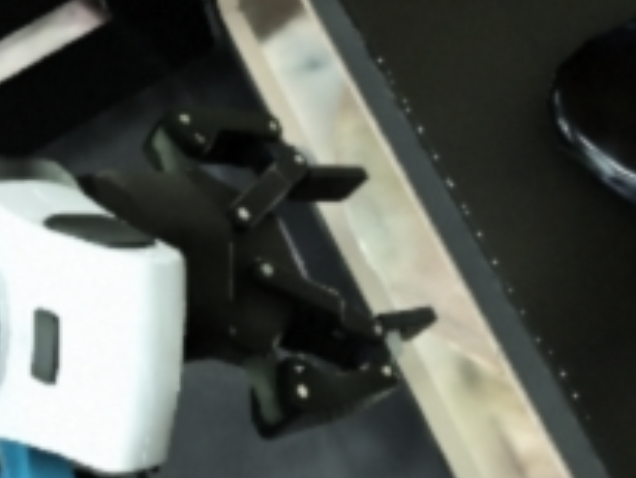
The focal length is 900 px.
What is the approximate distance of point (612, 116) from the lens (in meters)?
0.239

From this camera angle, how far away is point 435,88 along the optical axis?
256 millimetres

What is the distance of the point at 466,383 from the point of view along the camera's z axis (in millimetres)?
476

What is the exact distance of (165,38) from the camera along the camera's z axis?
1.864ft

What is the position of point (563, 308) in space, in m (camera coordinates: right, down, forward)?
(0.062, 0.018, 0.231)

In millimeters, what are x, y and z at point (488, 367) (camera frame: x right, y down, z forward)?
(86, 66, 458)

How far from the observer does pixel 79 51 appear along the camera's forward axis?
20.93 inches

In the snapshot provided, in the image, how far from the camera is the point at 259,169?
40.9 centimetres

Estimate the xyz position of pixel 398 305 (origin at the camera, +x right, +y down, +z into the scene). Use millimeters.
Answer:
(43, 37, 493)

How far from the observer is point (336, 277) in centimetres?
56.7

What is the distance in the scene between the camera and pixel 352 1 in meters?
0.268

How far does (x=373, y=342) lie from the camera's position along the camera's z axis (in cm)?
36.9
